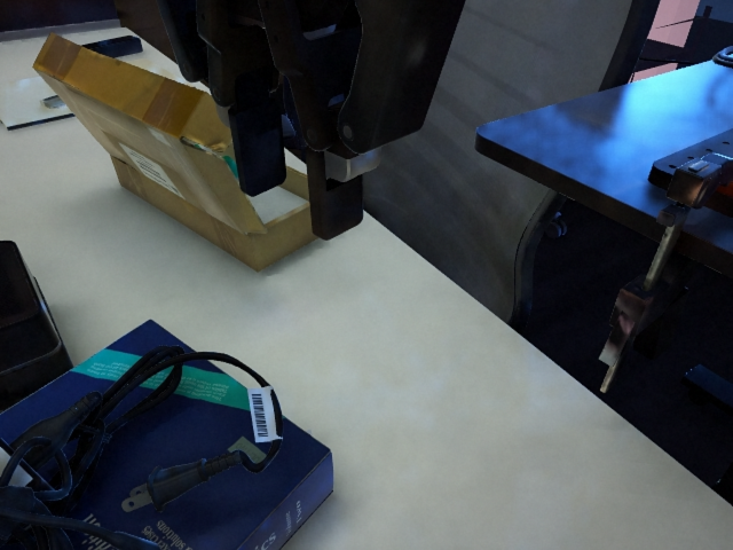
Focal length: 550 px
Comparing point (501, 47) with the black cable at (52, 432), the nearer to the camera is the black cable at (52, 432).
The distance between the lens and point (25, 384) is forty centimetres.
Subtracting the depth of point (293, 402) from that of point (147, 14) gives one hundred sixteen centimetres.
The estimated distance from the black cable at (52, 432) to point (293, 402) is seventeen centimetres.
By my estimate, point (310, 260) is fifty-seven centimetres from the camera.
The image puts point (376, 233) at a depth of sixty-one centimetres.
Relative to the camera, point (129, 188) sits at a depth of sixty-six centimetres.
